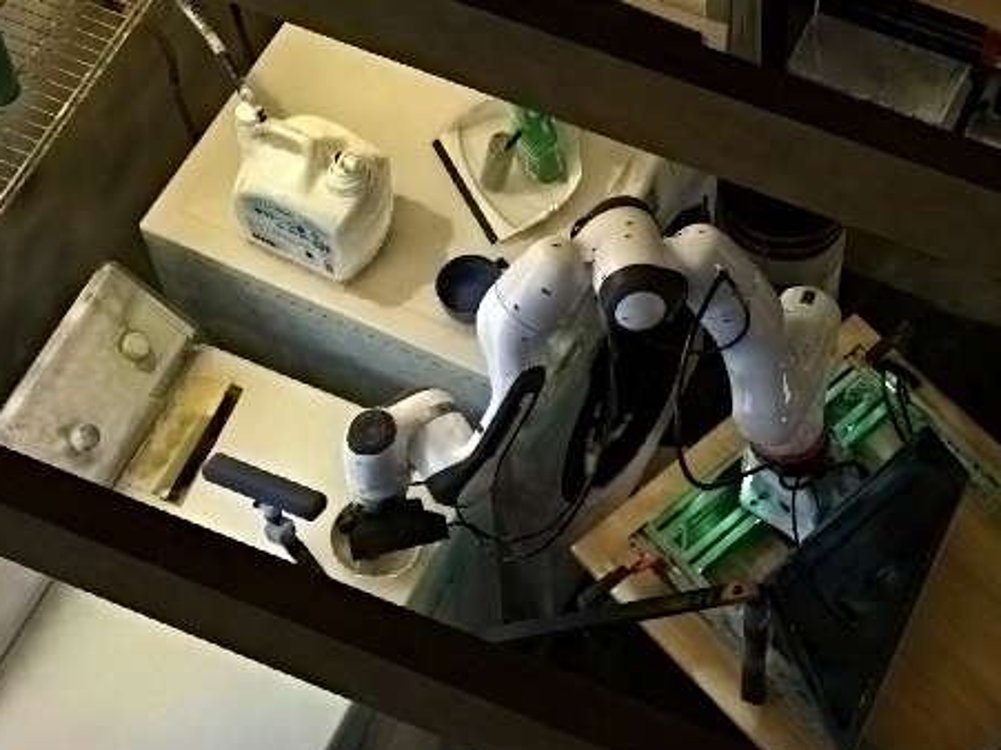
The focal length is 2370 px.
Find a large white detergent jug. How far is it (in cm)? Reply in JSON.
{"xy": [345, 180], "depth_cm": 359.2}
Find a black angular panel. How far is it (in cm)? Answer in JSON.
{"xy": [835, 675], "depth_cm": 343.3}
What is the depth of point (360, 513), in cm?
344.3
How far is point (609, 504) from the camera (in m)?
4.49
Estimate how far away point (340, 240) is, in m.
3.63
